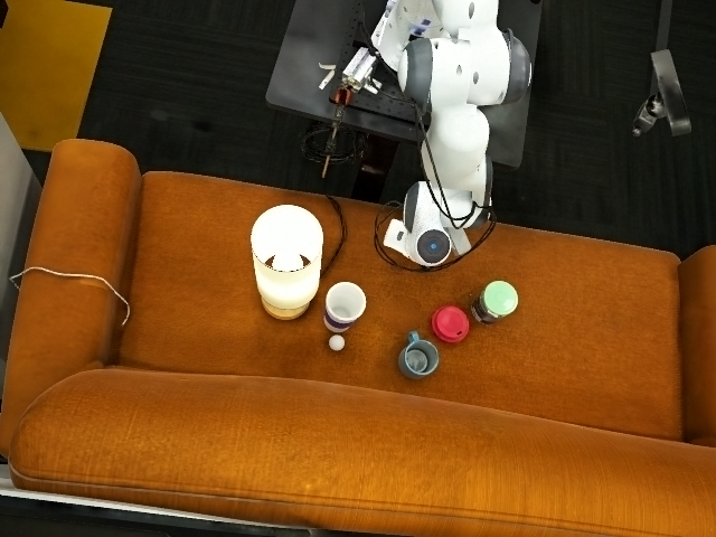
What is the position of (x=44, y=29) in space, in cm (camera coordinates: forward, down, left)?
(249.5, -81.9, 107.6)

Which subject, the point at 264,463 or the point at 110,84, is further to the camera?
the point at 110,84

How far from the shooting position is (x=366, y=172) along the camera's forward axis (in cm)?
194.1

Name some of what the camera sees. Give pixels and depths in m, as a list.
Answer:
- white table lamp [270,233]: 1.552 m
- container [489,319]: 1.779 m
- white cup [341,295]: 1.709 m
- pinkish-red lid [449,322]: 1.783 m
- blue cup [410,361]: 1.755 m

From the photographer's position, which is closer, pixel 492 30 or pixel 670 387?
pixel 492 30

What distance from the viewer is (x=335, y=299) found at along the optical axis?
5.640 feet

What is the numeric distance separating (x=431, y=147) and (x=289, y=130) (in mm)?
1315

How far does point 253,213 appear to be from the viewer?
6.114 ft

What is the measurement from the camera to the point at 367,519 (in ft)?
4.102

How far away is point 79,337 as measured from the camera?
1534 mm

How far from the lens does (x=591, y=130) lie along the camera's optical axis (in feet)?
8.798

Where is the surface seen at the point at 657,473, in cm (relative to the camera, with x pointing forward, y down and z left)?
(134.1, 37.8, -55.2)

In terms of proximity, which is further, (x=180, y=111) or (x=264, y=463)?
(x=180, y=111)

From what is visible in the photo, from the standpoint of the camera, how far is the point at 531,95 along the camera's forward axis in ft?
8.867

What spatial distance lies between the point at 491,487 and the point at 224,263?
86.3 centimetres

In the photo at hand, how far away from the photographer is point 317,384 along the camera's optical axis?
1.527 metres

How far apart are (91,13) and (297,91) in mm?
1300

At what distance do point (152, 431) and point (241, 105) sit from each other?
151.5cm
